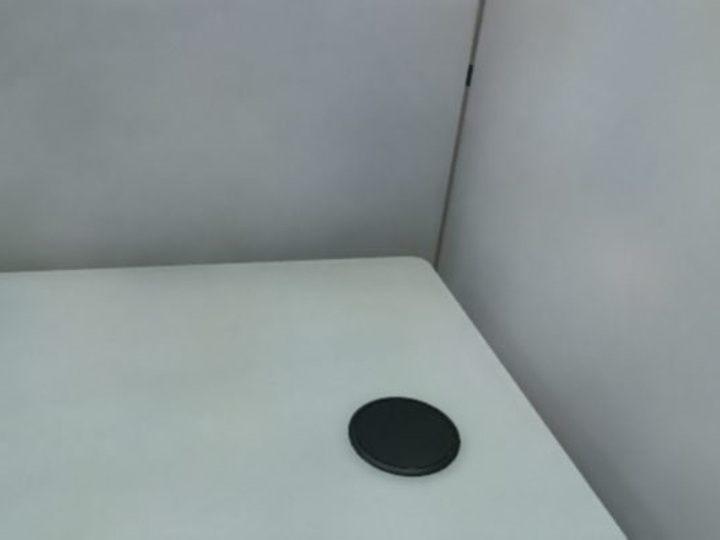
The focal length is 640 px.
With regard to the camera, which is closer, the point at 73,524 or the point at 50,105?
the point at 73,524

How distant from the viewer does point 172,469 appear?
0.986ft

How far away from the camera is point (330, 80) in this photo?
1.557 feet

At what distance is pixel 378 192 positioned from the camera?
0.54 meters

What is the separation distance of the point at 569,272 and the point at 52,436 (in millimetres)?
306

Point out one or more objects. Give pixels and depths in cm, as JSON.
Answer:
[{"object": "cable cover", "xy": [403, 434], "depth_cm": 33.1}]

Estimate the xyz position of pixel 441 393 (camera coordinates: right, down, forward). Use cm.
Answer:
(4.7, 7.1, 36.8)

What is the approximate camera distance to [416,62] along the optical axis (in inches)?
19.45

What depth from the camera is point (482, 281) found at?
1.672 feet

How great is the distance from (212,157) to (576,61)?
0.843ft

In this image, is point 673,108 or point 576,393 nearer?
point 673,108

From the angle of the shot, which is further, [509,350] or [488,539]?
[509,350]

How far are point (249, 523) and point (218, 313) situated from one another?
0.17 m

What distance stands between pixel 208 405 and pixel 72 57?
0.24 metres

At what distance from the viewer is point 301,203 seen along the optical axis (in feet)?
1.69

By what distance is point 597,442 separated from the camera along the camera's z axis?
379 mm

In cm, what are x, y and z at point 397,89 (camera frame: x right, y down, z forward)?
(3.0, -14.1, 49.9)

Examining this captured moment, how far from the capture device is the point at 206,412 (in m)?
0.34
